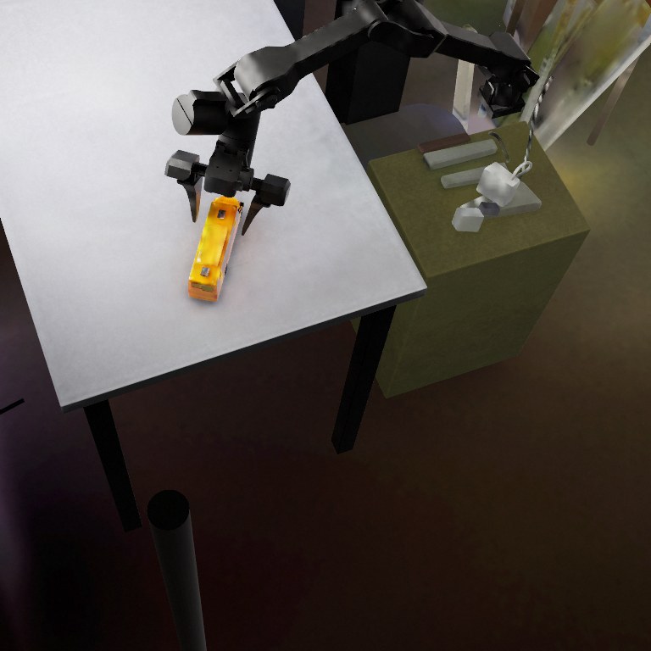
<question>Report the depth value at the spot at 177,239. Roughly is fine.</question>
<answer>About 1.5 metres.</answer>
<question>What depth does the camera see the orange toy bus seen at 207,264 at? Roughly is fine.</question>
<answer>I'd say 1.4 metres.</answer>
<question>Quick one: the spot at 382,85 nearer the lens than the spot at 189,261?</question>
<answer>No</answer>
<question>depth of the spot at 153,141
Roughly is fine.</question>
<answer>It's roughly 1.6 metres from the lens.</answer>
